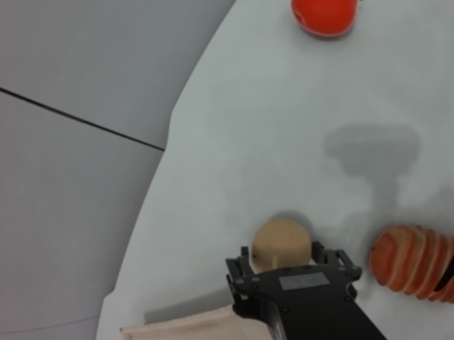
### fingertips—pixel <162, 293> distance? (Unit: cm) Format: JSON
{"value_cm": 19.9}

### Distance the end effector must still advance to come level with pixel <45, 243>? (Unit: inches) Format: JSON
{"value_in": 0.7}

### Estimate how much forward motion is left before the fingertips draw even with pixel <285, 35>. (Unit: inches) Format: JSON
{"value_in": 3.0}

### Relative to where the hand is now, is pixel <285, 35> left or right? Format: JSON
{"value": "right"}

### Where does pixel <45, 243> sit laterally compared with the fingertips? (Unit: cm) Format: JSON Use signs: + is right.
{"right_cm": -30.5}

